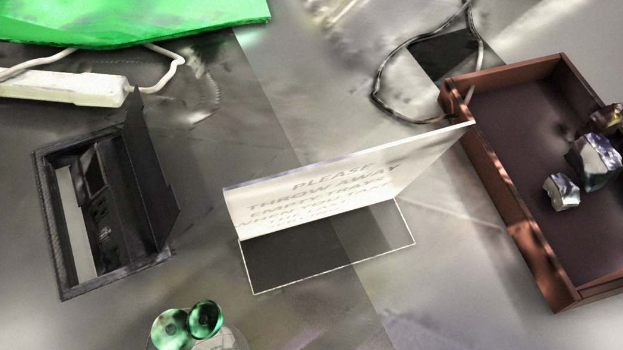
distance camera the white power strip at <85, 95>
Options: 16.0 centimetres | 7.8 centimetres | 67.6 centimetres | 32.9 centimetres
67.6 centimetres
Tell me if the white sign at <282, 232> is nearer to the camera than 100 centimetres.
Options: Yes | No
Yes
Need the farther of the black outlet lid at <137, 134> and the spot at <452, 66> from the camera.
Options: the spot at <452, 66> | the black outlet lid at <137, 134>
the spot at <452, 66>
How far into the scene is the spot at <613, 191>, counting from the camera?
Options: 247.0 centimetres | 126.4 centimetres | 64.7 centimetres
64.7 centimetres
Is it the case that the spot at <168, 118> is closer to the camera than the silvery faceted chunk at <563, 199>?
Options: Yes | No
No
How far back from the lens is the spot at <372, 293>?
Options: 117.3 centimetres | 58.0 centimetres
58.0 centimetres
